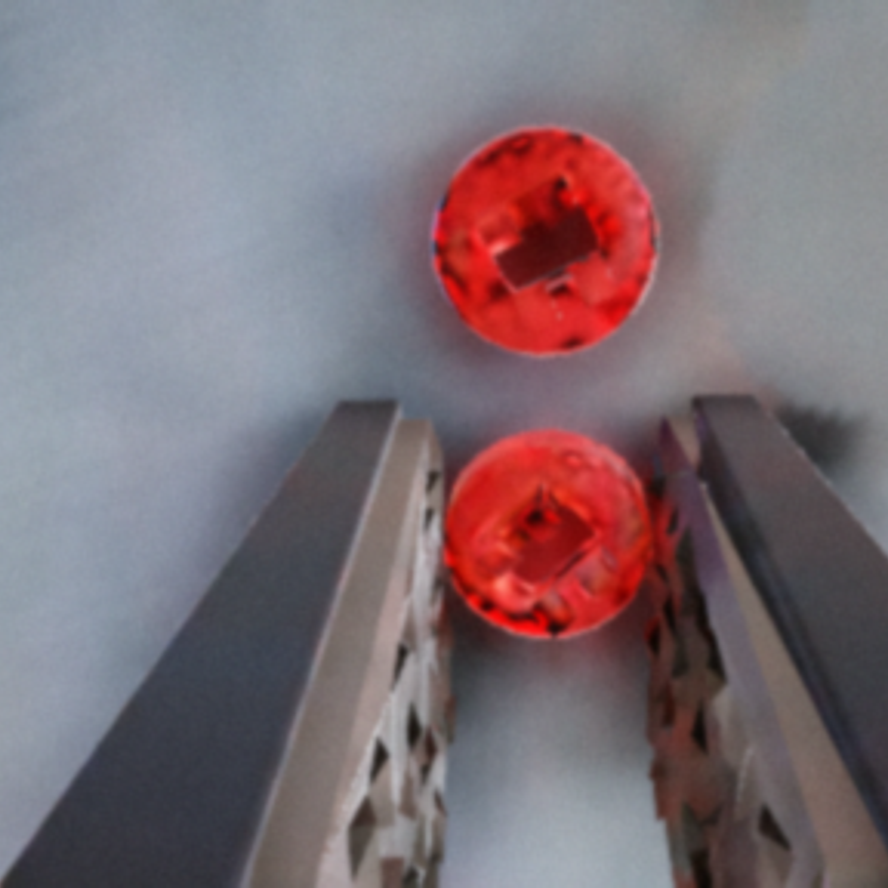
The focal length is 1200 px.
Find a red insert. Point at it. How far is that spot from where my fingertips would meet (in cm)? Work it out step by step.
Where the fingertips would meet: pixel (547, 586), depth ≈ 8.1 cm
Red insert: pixel (482, 541), depth ≈ 7.3 cm
Forward = object depth - fingertip depth = 7.3 - 8.1 = -0.8 cm
Right of the fingertips ≈ -0.4 cm
Down from the fingertips ≈ -0.4 cm
Straight-line distance = sqrt(forward^2 + right^2 + down^2) = sqrt((-0.8)^2 + (-0.4)^2 + (-0.4)^2) = 1.0 cm
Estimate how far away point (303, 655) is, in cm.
4.5
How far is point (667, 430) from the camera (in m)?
0.074
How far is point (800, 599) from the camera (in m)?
0.049
